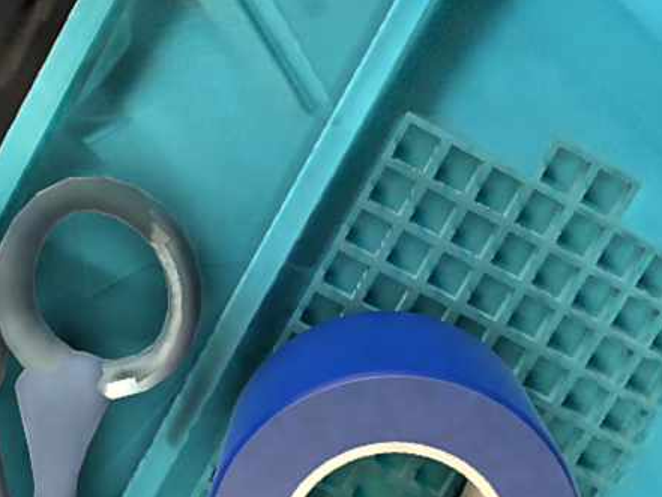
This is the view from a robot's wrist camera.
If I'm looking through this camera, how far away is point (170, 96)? Roughly 8.9 cm from the viewpoint.
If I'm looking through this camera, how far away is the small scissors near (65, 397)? Roughly 9.4 cm from the viewpoint.
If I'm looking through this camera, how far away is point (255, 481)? Roughly 8.8 cm from the viewpoint.
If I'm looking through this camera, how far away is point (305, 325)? Roughly 10.4 cm from the viewpoint.
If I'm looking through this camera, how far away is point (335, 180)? Roughly 9.4 cm from the viewpoint.
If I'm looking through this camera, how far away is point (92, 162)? Roughly 9.3 cm from the viewpoint.
